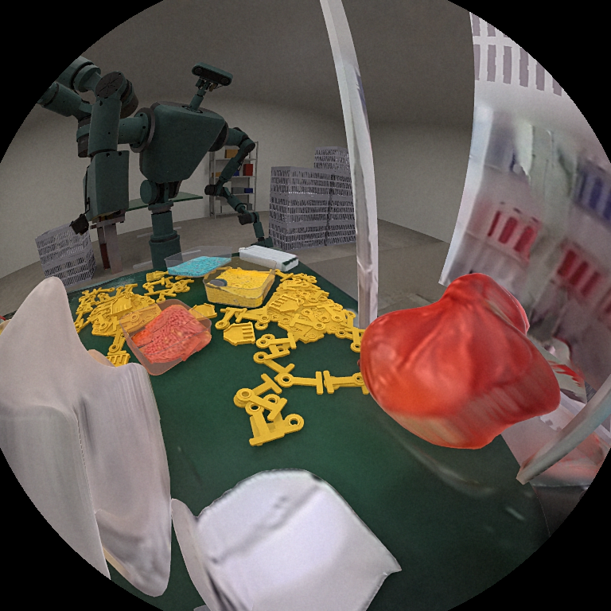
sensor-to-yellow t-shaped link located at (x=328, y=383) distance (inches): 10
Euclidean the yellow t-shaped link located at (x=328, y=383)–the spot at (x=86, y=307) (inches): 20
camera depth of the red plastic bag located at (x=478, y=357) (inches): 7
the white folded packet located at (x=293, y=564) distance from the red plastic bag located at (x=478, y=357) (inches): 9
farthest of the spot at (x=231, y=340) and the white folded packet located at (x=293, y=564): spot at (x=231, y=340)
the spot at (x=249, y=220) z-depth (inches): 43
